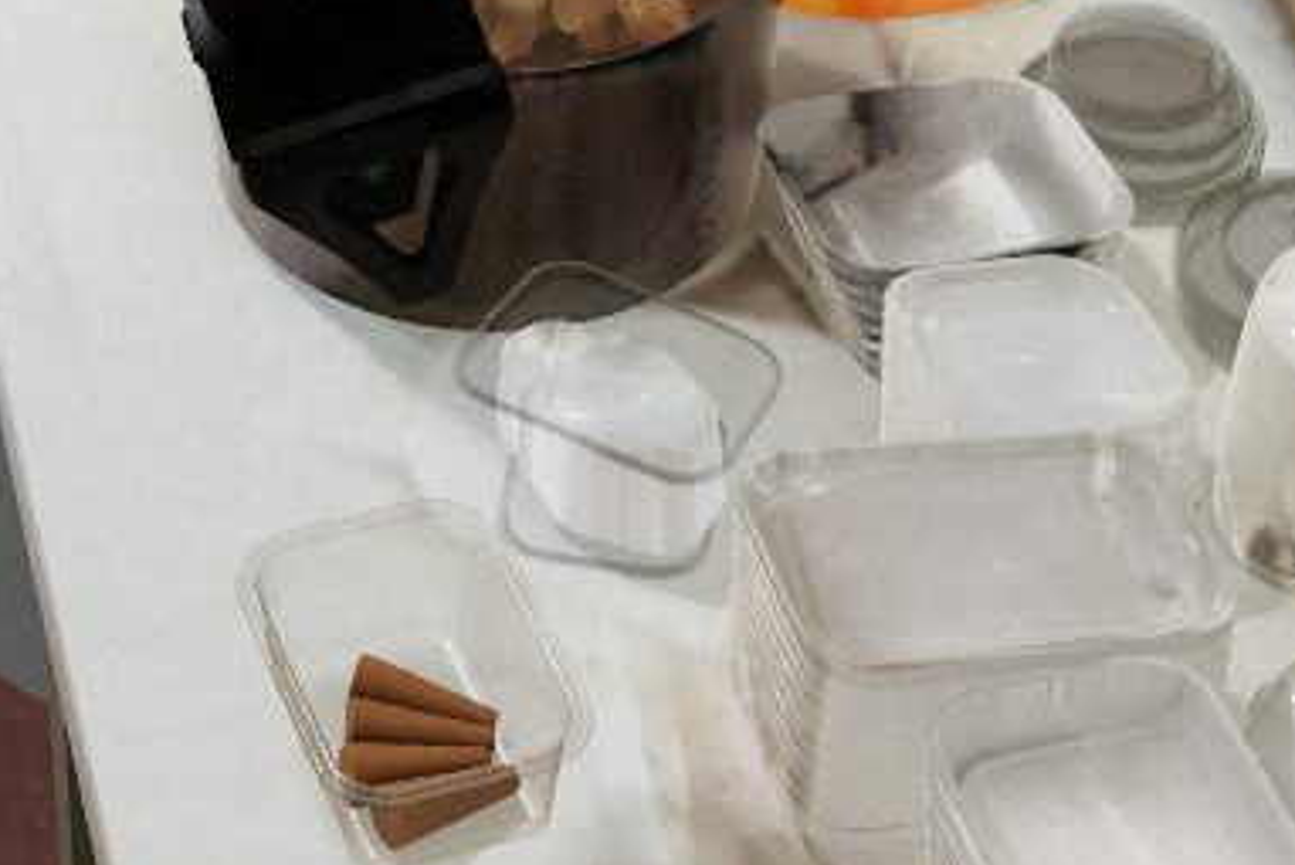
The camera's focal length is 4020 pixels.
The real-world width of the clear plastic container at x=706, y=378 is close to 85 mm.
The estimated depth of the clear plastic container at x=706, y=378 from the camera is 1136 mm.
